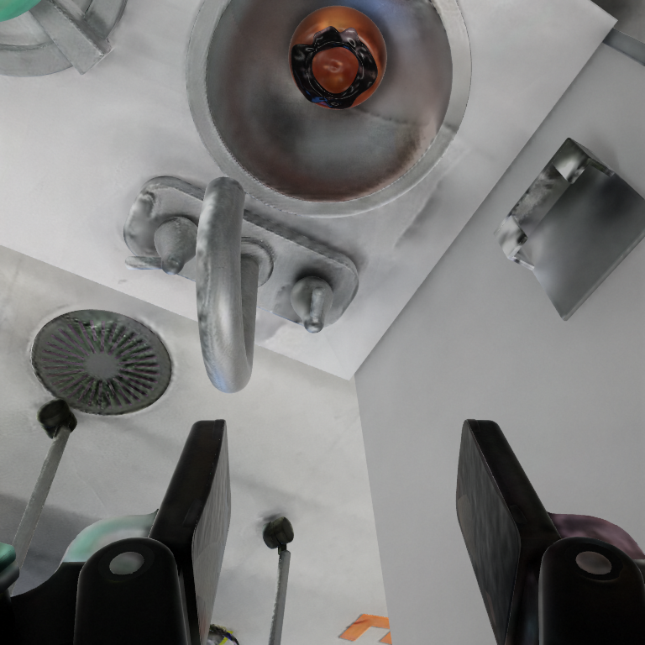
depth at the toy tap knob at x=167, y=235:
385 millimetres
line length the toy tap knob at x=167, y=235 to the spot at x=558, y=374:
233 millimetres
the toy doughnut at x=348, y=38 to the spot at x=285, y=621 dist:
1457 millimetres
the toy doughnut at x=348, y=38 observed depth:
379 millimetres
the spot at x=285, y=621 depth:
1536 millimetres
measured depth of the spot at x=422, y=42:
386 millimetres
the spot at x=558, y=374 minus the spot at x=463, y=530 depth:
180 millimetres
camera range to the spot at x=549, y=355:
314 millimetres
